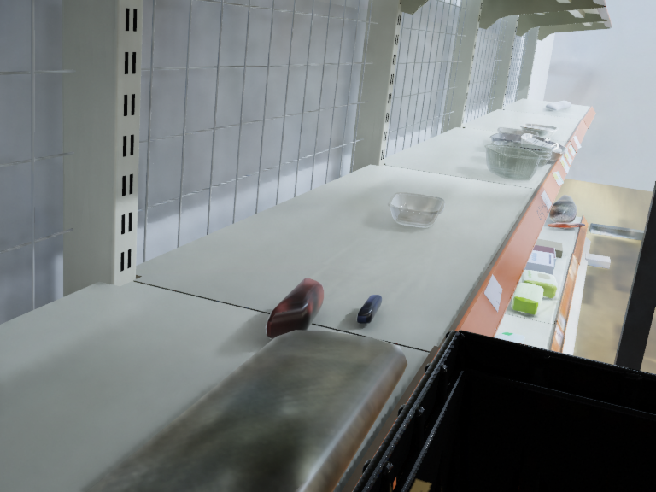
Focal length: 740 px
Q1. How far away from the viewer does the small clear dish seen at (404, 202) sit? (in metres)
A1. 0.988

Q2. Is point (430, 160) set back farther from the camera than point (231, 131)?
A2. Yes

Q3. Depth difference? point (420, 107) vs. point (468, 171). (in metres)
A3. 0.484

